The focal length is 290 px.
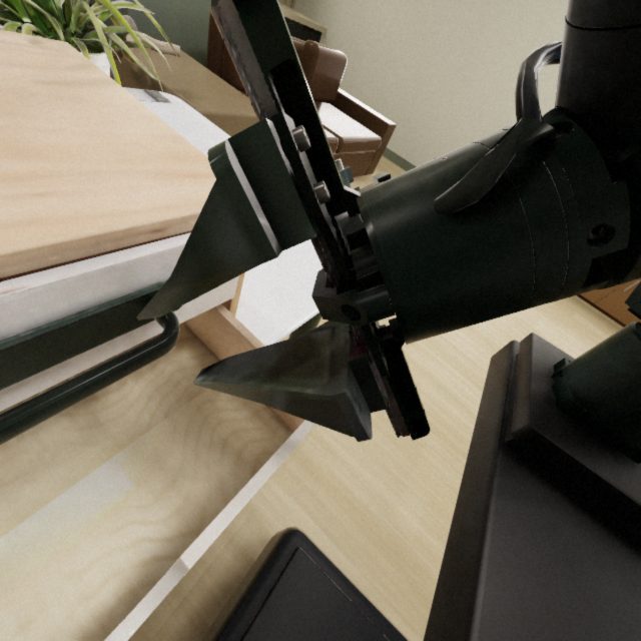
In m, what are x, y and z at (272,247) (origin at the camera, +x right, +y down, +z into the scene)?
(-0.012, -0.019, 0.076)

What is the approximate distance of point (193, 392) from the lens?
0.918 feet

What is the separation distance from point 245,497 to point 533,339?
25.5 cm

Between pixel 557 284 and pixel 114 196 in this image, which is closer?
pixel 557 284

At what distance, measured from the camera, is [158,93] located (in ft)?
2.582

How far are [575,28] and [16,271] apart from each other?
0.199m

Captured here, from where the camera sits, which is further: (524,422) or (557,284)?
(524,422)

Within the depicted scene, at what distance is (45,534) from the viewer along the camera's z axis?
18.8 centimetres

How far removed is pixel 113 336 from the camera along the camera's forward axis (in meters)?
0.173

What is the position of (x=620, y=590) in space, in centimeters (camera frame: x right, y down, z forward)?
(15.5, 13.9, 14.9)

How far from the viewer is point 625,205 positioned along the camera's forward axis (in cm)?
6.7

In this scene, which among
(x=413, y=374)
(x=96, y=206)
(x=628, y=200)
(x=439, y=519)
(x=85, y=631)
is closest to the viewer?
(x=628, y=200)

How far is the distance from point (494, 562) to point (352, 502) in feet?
3.348

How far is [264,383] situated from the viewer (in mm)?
116

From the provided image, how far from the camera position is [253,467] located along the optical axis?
257 millimetres

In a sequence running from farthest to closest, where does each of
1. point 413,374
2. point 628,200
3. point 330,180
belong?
1. point 413,374
2. point 330,180
3. point 628,200

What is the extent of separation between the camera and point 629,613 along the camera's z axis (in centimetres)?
14.2

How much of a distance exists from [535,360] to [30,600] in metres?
0.367

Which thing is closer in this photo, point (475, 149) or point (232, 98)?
point (475, 149)

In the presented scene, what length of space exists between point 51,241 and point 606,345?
12.08 inches

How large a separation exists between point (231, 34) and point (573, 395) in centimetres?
25.2

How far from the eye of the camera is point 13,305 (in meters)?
0.123

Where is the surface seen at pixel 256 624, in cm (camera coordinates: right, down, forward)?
(-12.4, 59.2, 56.1)
